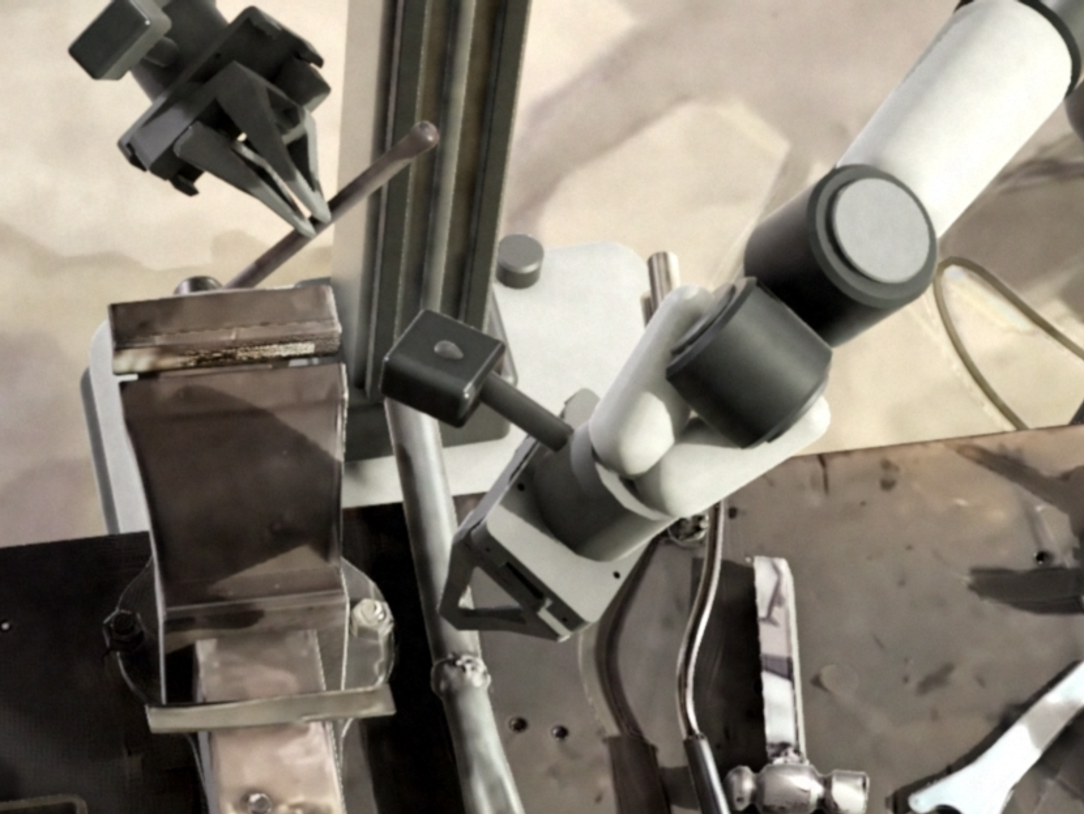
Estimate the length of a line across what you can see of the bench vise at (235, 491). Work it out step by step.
Real size ≈ 12.8 cm
Opposite edges: (226, 371), (248, 636)
Apparent size = √((248 − 226)² + (636 − 371)²) = 266 px
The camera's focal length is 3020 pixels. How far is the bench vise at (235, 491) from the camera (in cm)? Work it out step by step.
Distance = focal length × real size ÷ apparent size = 3020 × 12.8 ÷ 266 = 145.3 cm
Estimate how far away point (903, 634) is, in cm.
157.2
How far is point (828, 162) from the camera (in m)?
2.815
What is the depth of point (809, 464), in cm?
162.4
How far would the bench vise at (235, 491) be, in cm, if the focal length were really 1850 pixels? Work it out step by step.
Distance = focal length × real size ÷ apparent size = 1850 × 12.8 ÷ 266 = 89.0 cm
